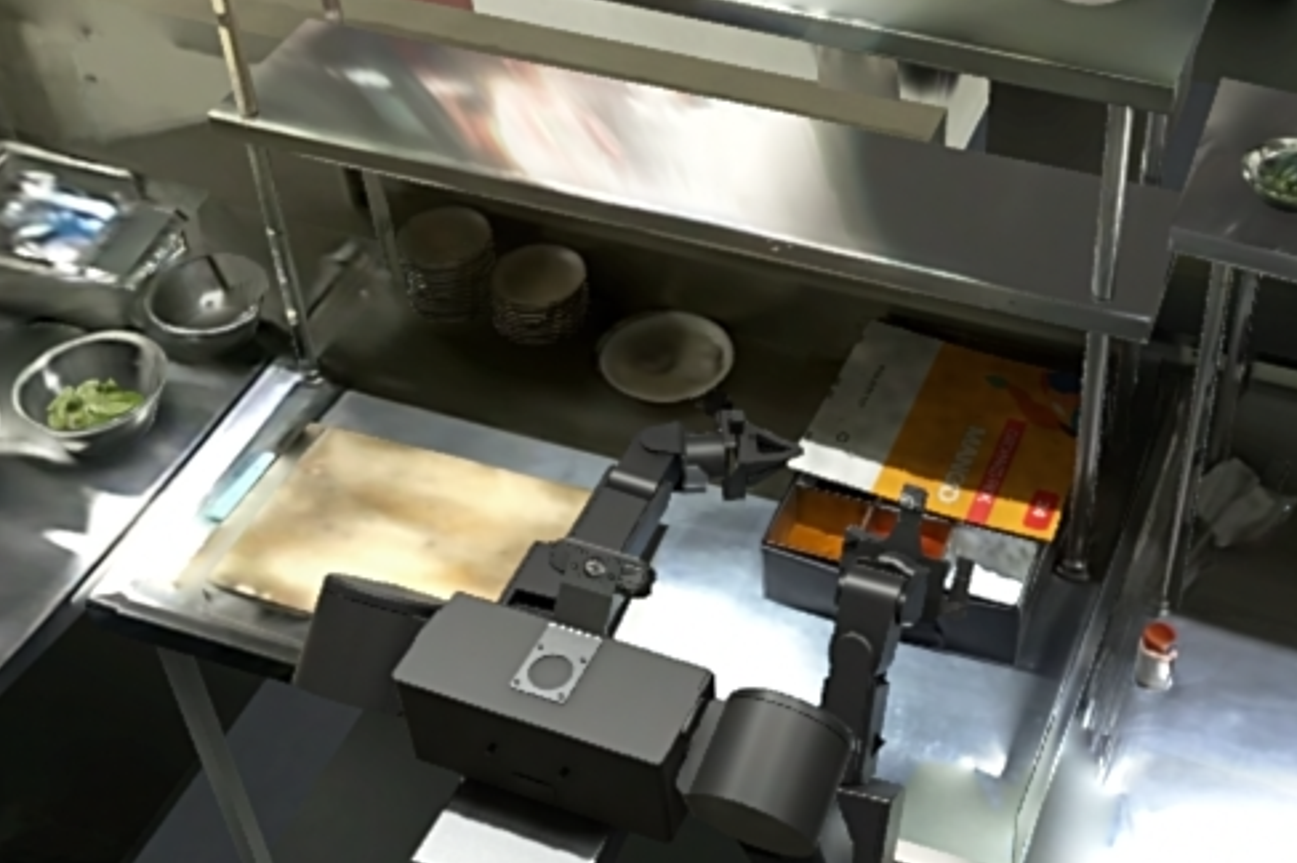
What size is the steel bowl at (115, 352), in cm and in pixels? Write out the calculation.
Real size ~ 19.9 cm
Edges: (13, 392), (159, 392)
Size in the image = 159 - 13 = 146 px
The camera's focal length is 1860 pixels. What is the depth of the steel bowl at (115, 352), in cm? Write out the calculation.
Distance from the camera = focal length * real size / size in the image = 1860 * 19.9 / 146 = 253.5 cm
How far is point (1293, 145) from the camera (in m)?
1.955
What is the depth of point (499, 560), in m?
2.279
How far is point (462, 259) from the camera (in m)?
2.594
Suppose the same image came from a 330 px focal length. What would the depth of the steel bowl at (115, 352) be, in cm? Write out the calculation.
Distance from the camera = focal length * real size / size in the image = 330 * 19.9 / 146 = 45.0 cm
